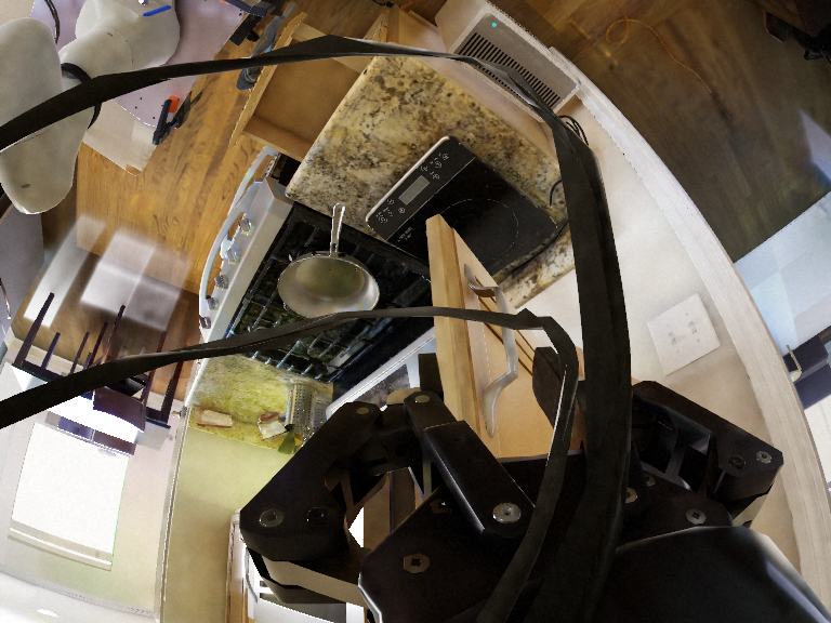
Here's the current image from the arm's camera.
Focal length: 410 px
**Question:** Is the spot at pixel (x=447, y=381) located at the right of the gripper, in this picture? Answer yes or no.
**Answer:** No.

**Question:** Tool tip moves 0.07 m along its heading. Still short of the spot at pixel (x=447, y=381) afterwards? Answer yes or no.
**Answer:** No.

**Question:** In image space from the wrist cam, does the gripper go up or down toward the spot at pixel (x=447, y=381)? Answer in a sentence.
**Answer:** Camera frame says down.

